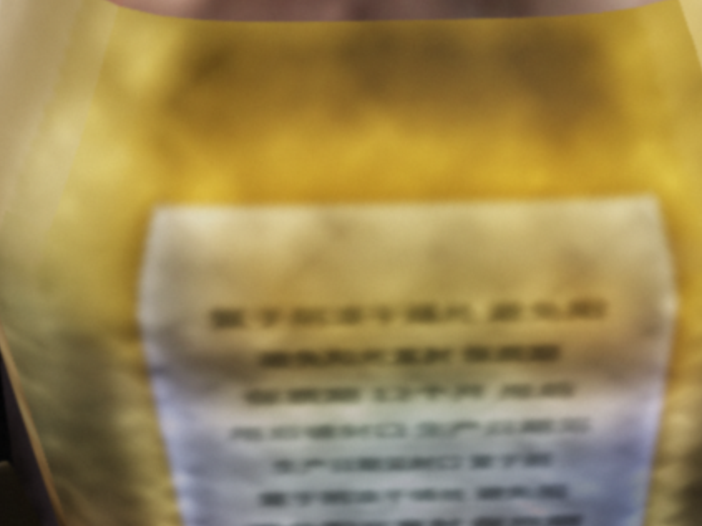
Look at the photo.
The distance from the camera to pixel [455, 50] comes out to 3.8 inches.
The z-distance from the camera to pixel [516, 496] is 4.7 inches.
Seen from the camera, pixel [473, 50] lies at a depth of 3.8 inches.
Of the two, pixel [495, 490] and pixel [462, 110], the farther is pixel [495, 490].
As far as I can tell, pixel [58, 48] is 4.0 inches from the camera.
The actual distance between pixel [430, 170] and pixel [473, 50] is close to 0.3 inches.
